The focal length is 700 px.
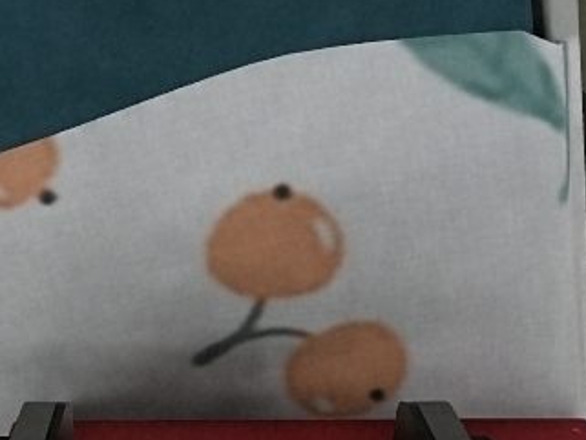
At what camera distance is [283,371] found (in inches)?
5.37

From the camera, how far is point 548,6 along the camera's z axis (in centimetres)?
12.1

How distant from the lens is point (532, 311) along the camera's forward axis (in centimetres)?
13.8

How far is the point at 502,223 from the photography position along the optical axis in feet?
0.43

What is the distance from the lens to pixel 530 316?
138 millimetres

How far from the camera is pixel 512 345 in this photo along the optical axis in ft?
0.46

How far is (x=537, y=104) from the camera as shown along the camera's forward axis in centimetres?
12.3

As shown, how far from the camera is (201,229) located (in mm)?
123

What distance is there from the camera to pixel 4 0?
10.4 centimetres
